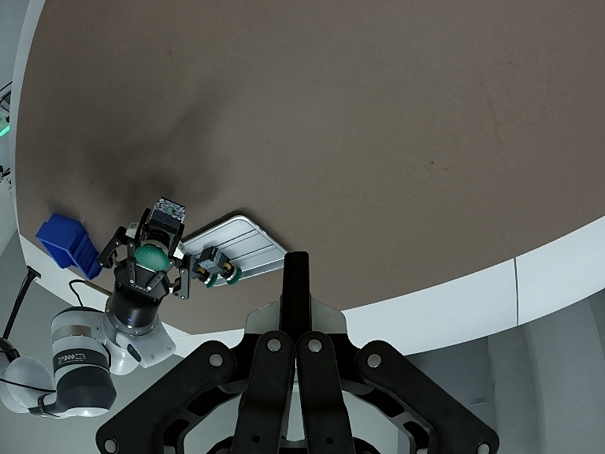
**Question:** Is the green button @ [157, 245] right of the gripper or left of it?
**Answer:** Left

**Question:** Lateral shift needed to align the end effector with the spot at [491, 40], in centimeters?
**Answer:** 18.3 cm to the right

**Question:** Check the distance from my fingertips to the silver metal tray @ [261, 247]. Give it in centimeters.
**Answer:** 34.3 cm

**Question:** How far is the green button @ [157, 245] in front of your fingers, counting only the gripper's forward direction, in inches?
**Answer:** 3.8 in

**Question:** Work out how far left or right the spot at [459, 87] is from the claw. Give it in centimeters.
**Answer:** 16.2 cm to the right

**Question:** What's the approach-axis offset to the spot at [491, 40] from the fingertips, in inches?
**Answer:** 6.7 in

